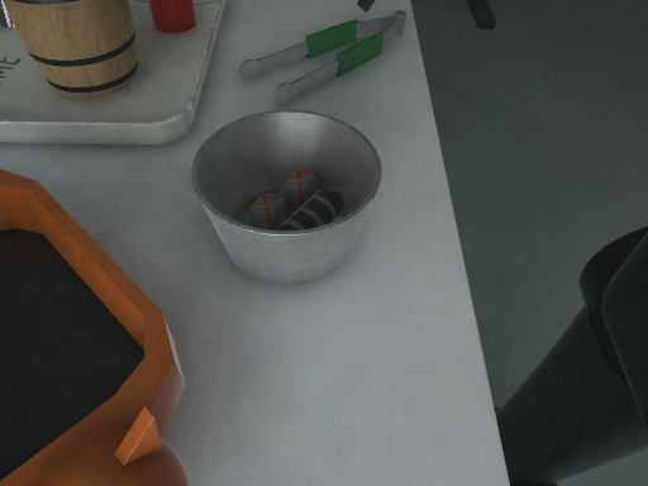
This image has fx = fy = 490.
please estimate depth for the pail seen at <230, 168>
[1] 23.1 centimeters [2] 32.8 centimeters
2

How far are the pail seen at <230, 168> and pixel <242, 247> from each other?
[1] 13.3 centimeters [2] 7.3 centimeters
2

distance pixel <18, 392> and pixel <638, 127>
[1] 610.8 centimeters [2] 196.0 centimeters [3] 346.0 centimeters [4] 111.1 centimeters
2

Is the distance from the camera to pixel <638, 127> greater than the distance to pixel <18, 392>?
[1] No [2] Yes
2

